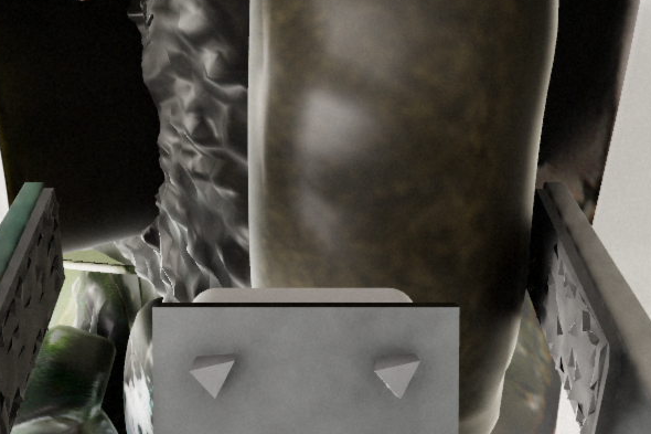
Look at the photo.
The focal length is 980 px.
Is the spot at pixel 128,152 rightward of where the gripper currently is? Nope.
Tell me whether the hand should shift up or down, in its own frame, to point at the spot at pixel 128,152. Down.
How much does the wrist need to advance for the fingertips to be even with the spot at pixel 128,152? 34.4 centimetres.
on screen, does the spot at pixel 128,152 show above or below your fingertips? Above.
